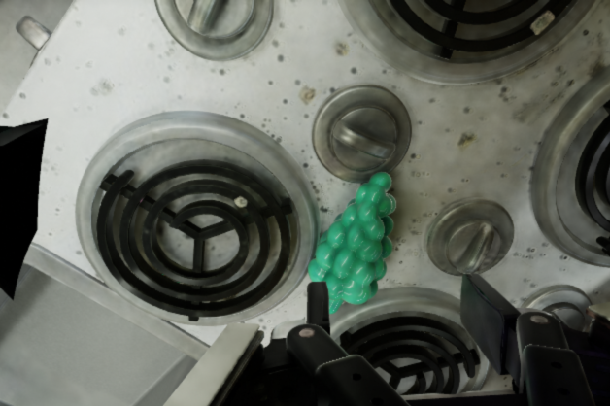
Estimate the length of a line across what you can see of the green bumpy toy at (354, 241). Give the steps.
Real size ≈ 3.7 cm
Opposite edges: (328, 229), (388, 257)
Size in pixels = sqrt((388 - 328)^2 + (257 - 229)^2) = 66 px
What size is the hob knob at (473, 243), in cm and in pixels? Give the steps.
Real size ≈ 3.4 cm
Opposite edges: (445, 258), (499, 231)
Size in pixels = sqrt((499 - 445)^2 + (258 - 231)^2) = 60 px
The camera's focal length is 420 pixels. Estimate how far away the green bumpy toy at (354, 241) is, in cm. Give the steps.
Distance from the camera = focal length * real size / size in pixels = 420 * 3.7 / 66 = 23.5 cm
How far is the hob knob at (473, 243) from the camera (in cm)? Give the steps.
Distance from the camera = focal length * real size / size in pixels = 420 * 3.4 / 60 = 23.8 cm
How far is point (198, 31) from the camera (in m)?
0.184
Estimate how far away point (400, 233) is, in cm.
25.3
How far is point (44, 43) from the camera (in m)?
0.223
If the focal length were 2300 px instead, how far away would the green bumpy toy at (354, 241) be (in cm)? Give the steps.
Distance from the camera = focal length * real size / size in pixels = 2300 * 3.7 / 66 = 128.9 cm
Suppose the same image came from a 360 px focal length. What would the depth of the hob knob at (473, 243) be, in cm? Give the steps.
Distance from the camera = focal length * real size / size in pixels = 360 * 3.4 / 60 = 20.4 cm
